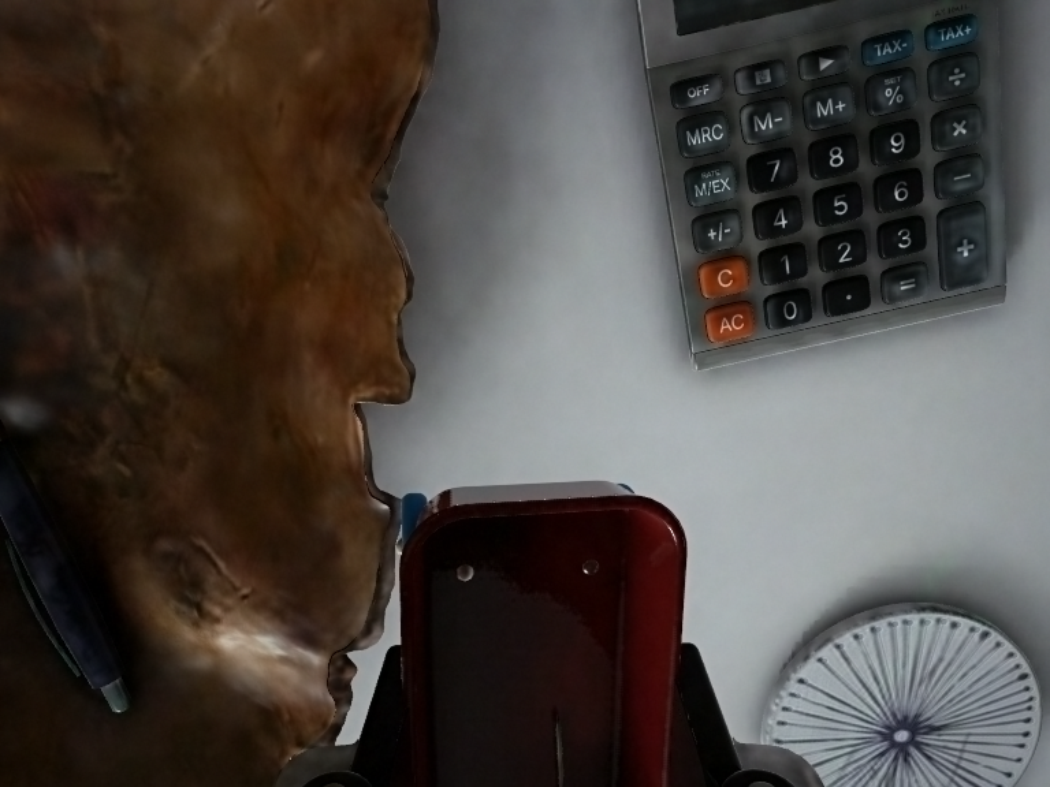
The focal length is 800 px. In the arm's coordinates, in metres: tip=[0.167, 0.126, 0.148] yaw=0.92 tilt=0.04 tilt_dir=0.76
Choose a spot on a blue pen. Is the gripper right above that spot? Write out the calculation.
Blue pen: pixel (62, 578)
Going straight down, the gripper lands at: (522, 476)
Gap right in the picture ≈ -0.137 m
Gap up in the picture ≈ -0.018 m
Picture right, in the arm's axes = (cos(yaw), sin(yaw)) = (cos(0.92), sin(0.92)) = (0.606, 0.796)
Picture up, in the arm's axes = (-sin(yaw), cos(yaw)) = (-0.796, 0.606)
Move = gap right × picture right + gap up × picture up = -0.137 × (0.606, 0.796) + (-0.018) × (-0.796, 0.606) = (-0.069, -0.120) m
Goal = tip + move = (0.167, 0.126) + (-0.069, -0.120) = (0.098, 0.006) m
Length of the move = √((-0.069)² + (-0.120)²) = 0.138 m
Lined up (within 0.02 m)? 0.138 ≥ 0.02, so no
